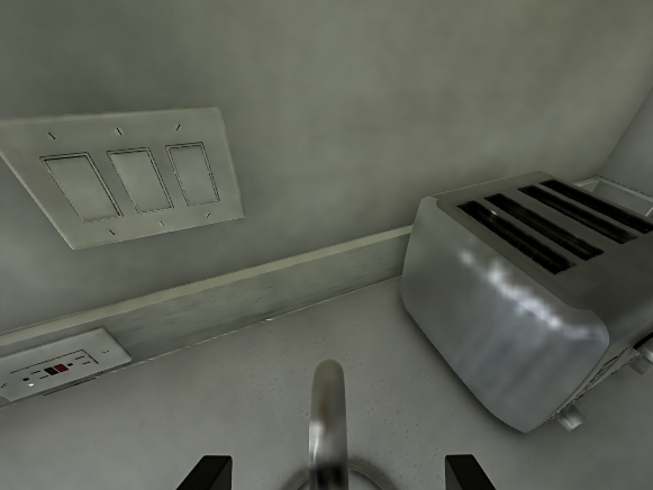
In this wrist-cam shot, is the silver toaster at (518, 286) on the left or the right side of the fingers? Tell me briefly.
Looks like right.
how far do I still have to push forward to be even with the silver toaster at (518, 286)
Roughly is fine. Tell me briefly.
19 cm.
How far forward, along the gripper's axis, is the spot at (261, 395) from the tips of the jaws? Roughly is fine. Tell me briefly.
30 cm forward.
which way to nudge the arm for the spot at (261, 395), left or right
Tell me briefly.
Hmm, left.
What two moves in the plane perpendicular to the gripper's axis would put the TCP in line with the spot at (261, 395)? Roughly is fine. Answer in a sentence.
Move the gripper 12 cm left and 10 cm down.
